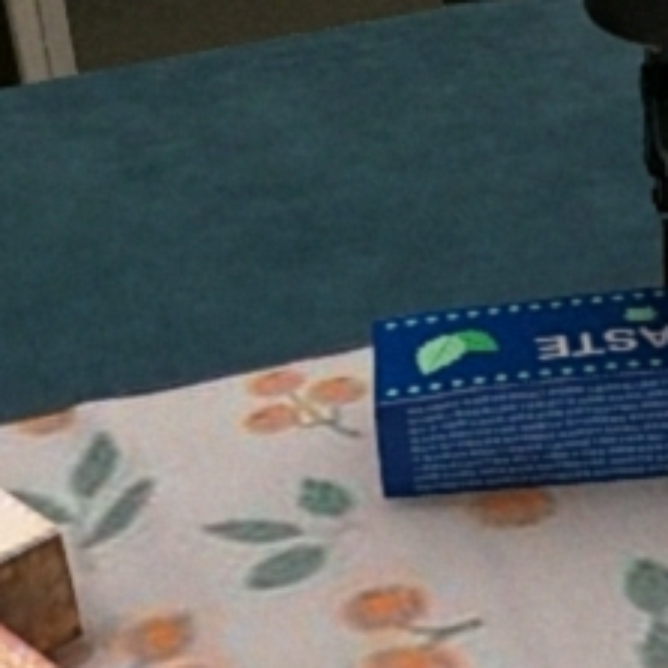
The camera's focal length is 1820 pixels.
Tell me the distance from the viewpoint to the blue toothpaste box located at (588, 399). Relative to the camera, the blue toothpaste box located at (588, 399) sits at a depth of 536 millimeters.
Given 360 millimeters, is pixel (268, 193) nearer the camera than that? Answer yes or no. No.
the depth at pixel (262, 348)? Seen from the camera, pixel (262, 348) lies at a depth of 656 millimeters.
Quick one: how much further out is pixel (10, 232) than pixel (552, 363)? Along the optical axis, pixel (10, 232) is offset behind pixel (552, 363) by 233 millimeters.
